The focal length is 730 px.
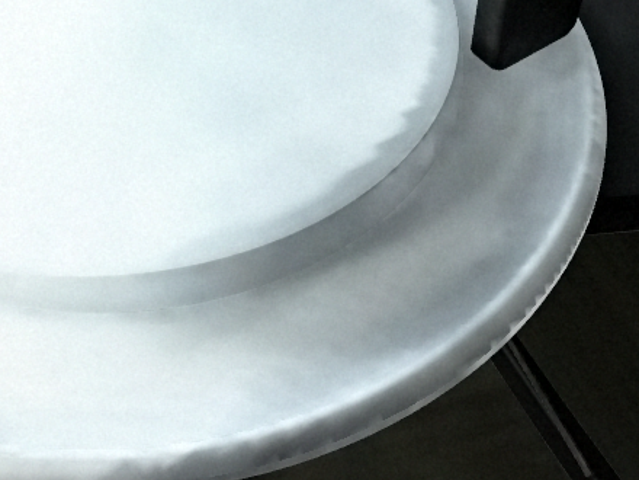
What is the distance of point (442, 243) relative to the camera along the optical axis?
0.13 m

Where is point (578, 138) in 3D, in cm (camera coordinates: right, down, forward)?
(4.7, -1.9, 14.2)

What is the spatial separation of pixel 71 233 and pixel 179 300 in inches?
0.81

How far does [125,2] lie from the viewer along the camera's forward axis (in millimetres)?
151

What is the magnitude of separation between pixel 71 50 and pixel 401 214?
0.07 meters

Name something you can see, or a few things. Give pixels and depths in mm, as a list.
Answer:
- white plate (190, 191): 120 mm

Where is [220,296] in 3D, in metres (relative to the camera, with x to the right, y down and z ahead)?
(-0.016, 0.009, 0.117)

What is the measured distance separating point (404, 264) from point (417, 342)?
0.01 m

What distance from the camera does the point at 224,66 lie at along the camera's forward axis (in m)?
0.14

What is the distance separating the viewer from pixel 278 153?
126mm

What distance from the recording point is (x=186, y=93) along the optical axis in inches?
5.30

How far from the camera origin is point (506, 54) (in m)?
0.15

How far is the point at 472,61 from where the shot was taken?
15.4cm

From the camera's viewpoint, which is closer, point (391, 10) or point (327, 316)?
point (327, 316)

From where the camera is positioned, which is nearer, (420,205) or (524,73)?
(420,205)

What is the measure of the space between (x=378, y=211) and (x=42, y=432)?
6.4 cm

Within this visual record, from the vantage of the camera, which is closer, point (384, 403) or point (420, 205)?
point (384, 403)

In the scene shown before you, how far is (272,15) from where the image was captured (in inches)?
5.89
